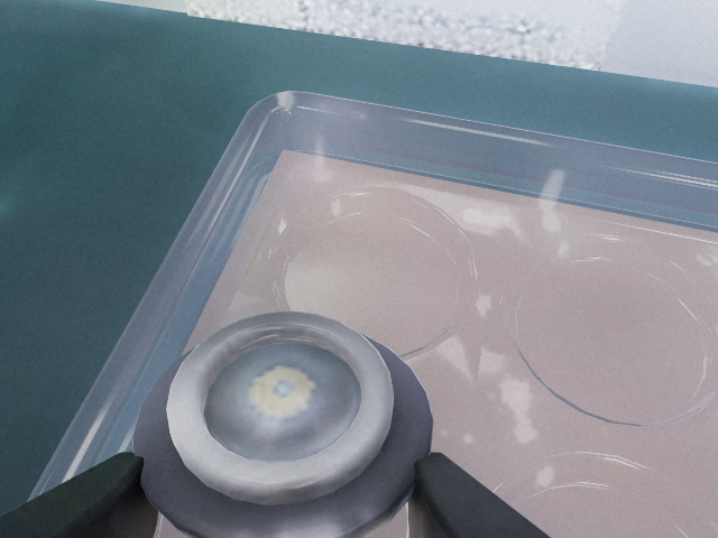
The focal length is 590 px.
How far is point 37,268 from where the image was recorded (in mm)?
157

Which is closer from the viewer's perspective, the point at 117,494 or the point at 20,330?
the point at 117,494

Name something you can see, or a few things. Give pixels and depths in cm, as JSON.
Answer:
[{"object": "round flanged component", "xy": [242, 432], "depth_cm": 7.4}]

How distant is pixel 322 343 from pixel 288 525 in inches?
1.07

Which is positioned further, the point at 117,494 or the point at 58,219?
the point at 58,219

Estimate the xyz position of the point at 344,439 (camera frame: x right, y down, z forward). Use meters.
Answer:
(-0.002, 0.021, 0.072)

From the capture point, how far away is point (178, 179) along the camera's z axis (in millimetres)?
176

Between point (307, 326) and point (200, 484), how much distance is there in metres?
0.027

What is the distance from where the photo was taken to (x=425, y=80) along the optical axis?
0.675 feet

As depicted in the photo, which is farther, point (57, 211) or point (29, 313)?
point (57, 211)

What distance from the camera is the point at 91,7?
230 mm

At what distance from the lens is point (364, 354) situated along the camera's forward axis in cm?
8.2

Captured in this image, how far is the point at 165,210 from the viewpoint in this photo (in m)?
0.169

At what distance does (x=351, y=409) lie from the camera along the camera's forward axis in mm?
77

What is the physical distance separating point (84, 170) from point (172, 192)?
0.030 m

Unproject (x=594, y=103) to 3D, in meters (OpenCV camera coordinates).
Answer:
(0.078, -0.055, 0.199)

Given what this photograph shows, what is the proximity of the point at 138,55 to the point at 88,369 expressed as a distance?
12.6 centimetres

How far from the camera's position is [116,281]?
0.154 m
